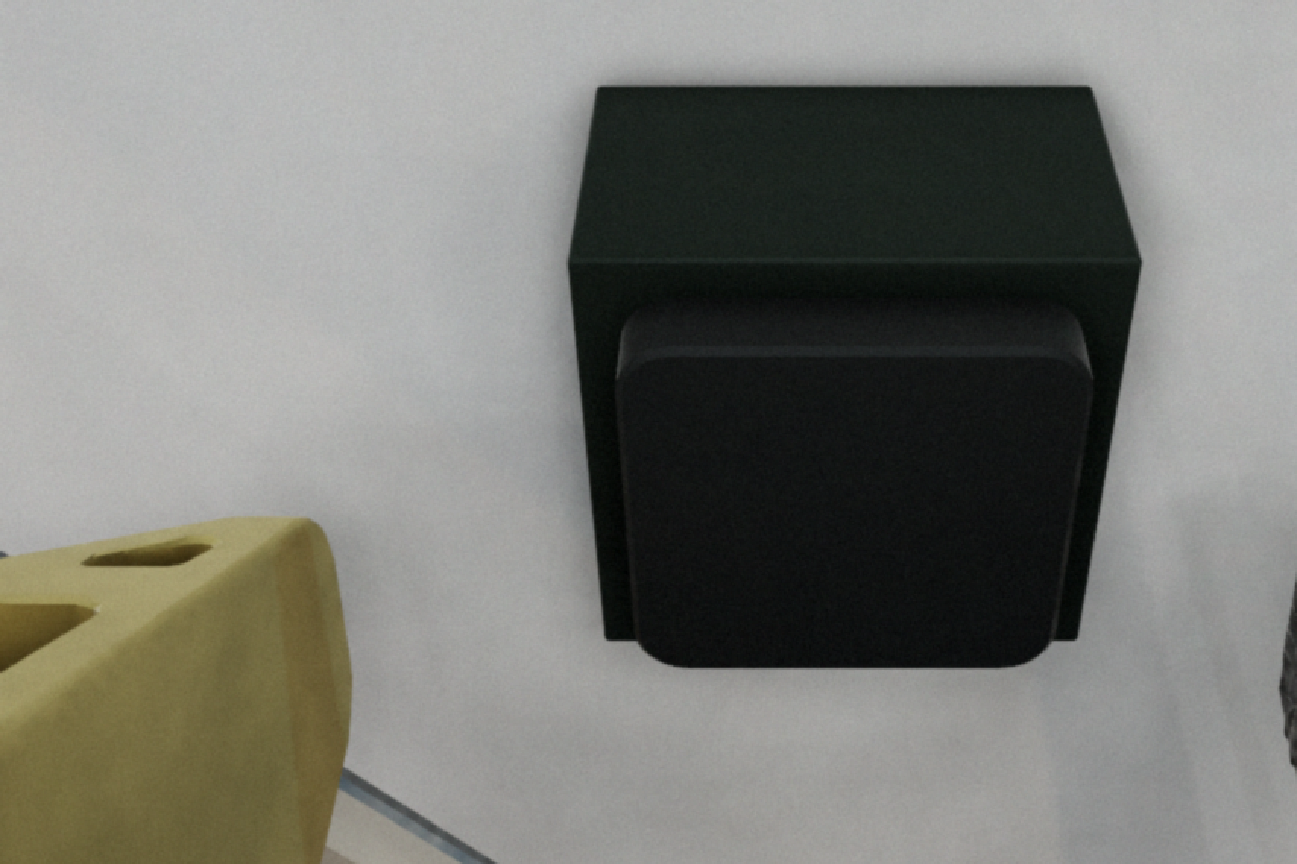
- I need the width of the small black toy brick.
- around 3.2 centimetres
